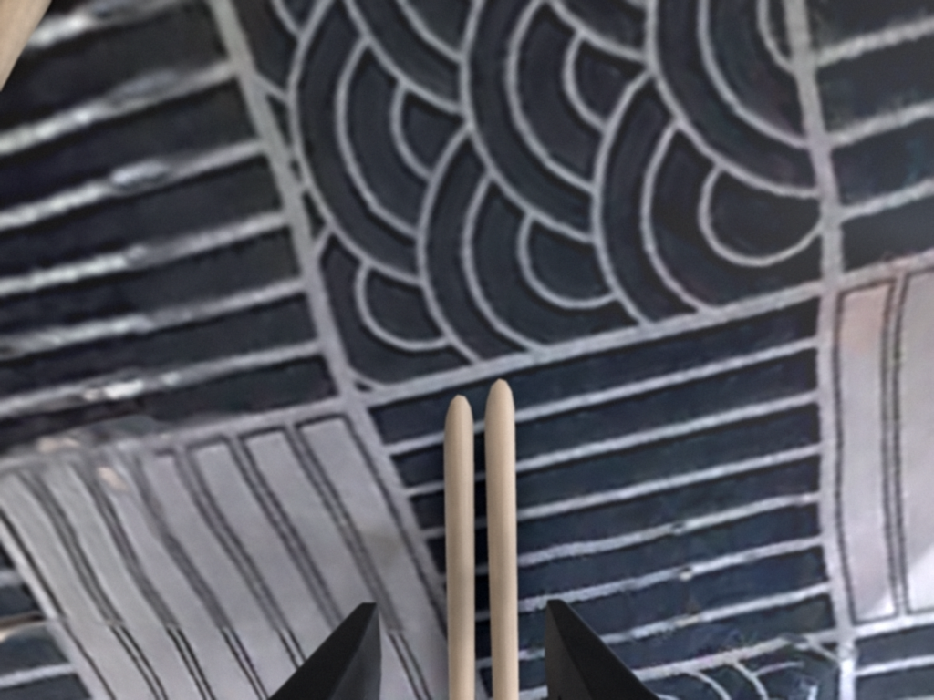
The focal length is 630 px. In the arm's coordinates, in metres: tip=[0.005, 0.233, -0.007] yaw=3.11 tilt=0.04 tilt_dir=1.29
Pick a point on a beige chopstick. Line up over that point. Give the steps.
Beige chopstick: pixel (462, 413)
Where the gripper would land: (463, 598)
Offset right in the image ≈ 0.001 m
Offset up in the image ≈ 0.037 m
Image right, in the arm's axes = (cos(yaw), sin(yaw)) = (cos(3.11), sin(3.11)) = (-1.000, 0.032)
Image up, in the arm's axes = (-sin(yaw), cos(yaw)) = (-0.032, -1.000)
Move = offset right × image right + offset up × image up = 0.001 × (-1.000, 0.032) + 0.037 × (-0.032, -1.000) = (-0.002, -0.037) m
Target = tip + move = (0.005, 0.233) + (-0.002, -0.037) = (0.003, 0.196) m
Distance to move = √((-0.002)² + (-0.037)²) = 0.037 m
Lined up to begin with (within 0.02 m)? 0.037 ≥ 0.02, so no
